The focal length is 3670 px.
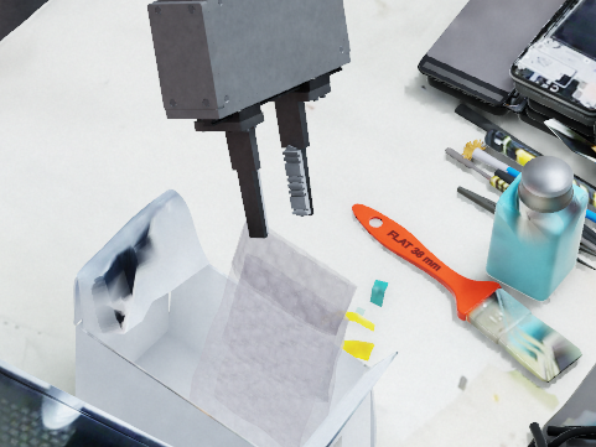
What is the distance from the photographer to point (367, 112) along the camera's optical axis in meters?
2.624

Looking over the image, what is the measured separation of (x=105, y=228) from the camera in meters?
2.548

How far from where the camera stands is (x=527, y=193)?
8.073 ft

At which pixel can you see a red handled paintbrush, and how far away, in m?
[487,308], 2.495 m

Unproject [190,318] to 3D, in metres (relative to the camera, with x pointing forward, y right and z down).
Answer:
(2.466, -0.073, 0.064)

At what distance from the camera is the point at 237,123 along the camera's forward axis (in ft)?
7.445

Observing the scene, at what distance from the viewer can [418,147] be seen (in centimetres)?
260.2

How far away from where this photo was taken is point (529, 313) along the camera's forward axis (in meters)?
2.494

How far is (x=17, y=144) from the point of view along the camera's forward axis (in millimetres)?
2597

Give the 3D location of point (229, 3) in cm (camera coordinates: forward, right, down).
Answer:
(225.3, -4.2, -13.6)

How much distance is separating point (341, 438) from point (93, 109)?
382 mm

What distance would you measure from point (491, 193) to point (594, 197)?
0.073 metres

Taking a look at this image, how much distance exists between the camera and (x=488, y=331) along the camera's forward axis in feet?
8.149

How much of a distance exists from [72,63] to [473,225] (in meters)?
0.322
